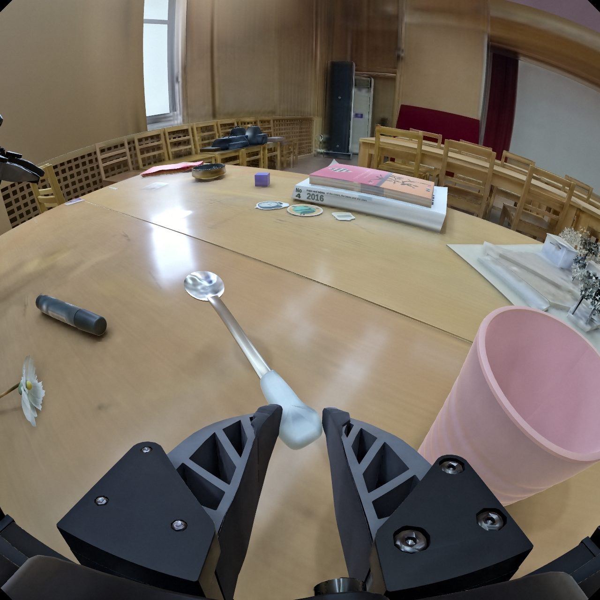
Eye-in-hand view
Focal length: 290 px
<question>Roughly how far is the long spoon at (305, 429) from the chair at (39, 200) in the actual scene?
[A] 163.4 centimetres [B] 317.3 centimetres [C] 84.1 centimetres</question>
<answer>[A]</answer>
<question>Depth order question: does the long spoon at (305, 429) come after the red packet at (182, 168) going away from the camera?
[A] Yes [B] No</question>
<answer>[B]</answer>
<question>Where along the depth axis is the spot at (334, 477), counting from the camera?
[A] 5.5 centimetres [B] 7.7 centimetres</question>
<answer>[B]</answer>
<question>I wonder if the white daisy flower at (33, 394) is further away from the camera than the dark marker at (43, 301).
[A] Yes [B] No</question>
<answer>[B]</answer>
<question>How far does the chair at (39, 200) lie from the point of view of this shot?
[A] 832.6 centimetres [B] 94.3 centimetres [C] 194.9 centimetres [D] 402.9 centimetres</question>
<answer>[B]</answer>
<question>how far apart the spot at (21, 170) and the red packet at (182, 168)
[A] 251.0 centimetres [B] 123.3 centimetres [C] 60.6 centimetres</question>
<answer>[C]</answer>
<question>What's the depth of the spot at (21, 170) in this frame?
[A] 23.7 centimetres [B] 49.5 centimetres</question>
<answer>[A]</answer>
